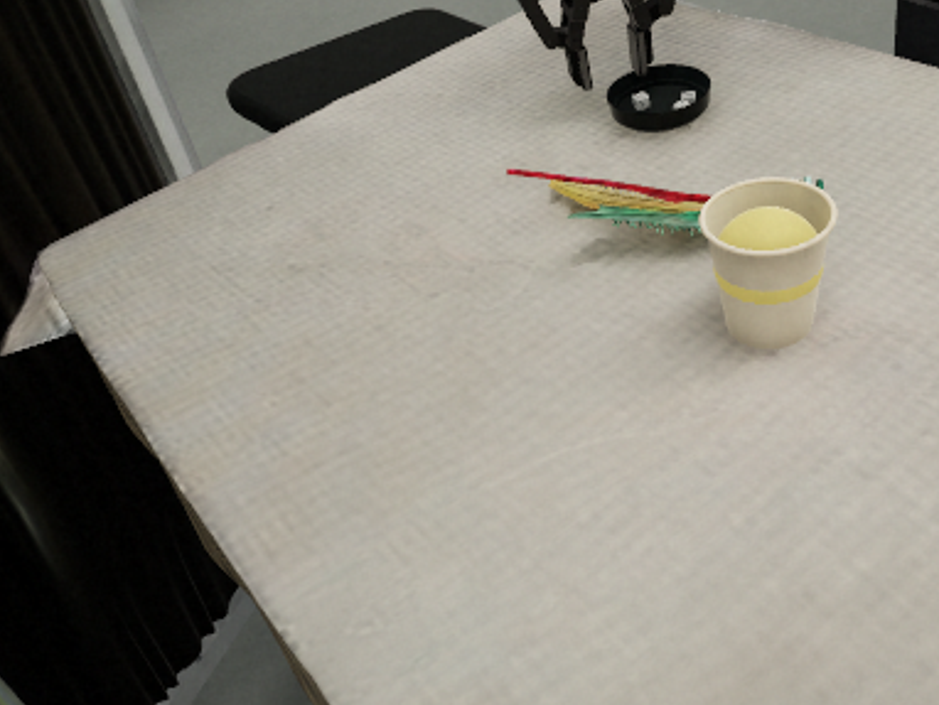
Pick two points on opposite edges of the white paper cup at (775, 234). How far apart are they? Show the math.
Real size: about 6.4 cm
Edges: (703, 234), (827, 234)
Size in pixels = 827 - 703 = 124 px
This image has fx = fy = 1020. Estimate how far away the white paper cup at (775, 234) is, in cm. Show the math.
Distance from the camera = focal length * real size / size in pixels = 1020 * 6.4 / 124 = 52.6 cm
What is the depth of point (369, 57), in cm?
165.1
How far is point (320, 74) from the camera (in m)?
1.637
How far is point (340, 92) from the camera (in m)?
1.571
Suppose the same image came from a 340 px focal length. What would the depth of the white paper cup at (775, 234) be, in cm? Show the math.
Distance from the camera = focal length * real size / size in pixels = 340 * 6.4 / 124 = 17.5 cm
